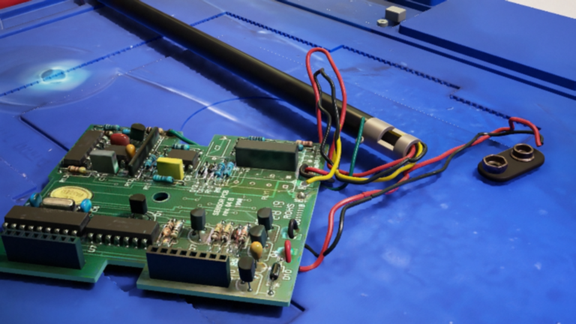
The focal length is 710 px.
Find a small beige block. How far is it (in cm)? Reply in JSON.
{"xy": [400, 16], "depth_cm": 32.8}
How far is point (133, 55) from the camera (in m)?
0.307
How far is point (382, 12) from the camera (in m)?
0.346
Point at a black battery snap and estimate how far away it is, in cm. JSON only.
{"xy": [523, 158], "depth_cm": 22.5}
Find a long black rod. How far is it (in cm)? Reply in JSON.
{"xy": [298, 99], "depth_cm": 24.7}
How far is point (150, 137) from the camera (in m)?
0.230
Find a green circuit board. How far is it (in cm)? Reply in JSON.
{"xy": [243, 201], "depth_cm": 20.8}
